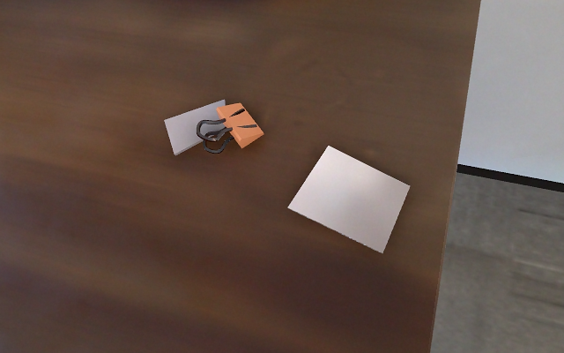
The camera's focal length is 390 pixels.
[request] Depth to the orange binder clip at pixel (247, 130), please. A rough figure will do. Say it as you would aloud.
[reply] Seventeen centimetres
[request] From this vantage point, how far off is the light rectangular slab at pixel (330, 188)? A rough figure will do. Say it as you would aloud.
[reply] Sixteen centimetres
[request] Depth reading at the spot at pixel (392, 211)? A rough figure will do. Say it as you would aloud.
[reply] Fifteen centimetres
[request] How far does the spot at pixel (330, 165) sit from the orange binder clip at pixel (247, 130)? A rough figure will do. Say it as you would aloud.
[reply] Four centimetres
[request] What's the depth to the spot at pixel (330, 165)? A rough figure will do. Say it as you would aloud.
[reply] Sixteen centimetres
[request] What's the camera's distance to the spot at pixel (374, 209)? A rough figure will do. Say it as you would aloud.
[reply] Fifteen centimetres
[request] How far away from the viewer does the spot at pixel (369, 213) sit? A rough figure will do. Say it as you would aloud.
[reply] Fifteen centimetres
